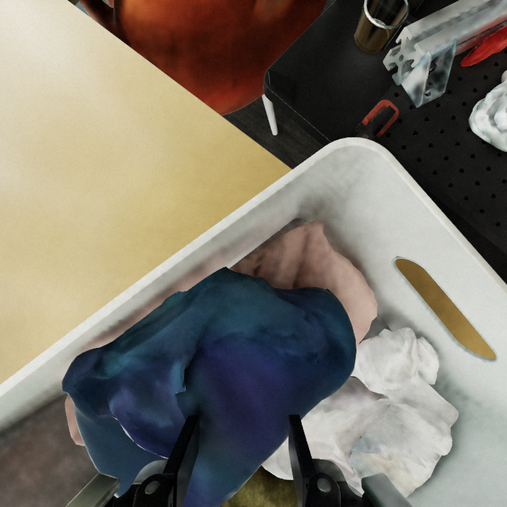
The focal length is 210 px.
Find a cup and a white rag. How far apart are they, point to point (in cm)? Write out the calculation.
Cup: pixel (371, 20), depth ≈ 25.1 cm
White rag: pixel (496, 117), depth ≈ 25.1 cm
Gap in the image plane ≈ 19.3 cm
Depth gap = 25.1 − 25.1 = 0.0 cm
Distance = √(gap in the image plane² + depth gap²) = √(19.3² + 0.0²) = 19.3 cm
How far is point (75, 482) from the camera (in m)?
0.204
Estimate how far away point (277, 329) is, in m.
0.130
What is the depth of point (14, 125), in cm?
27.8
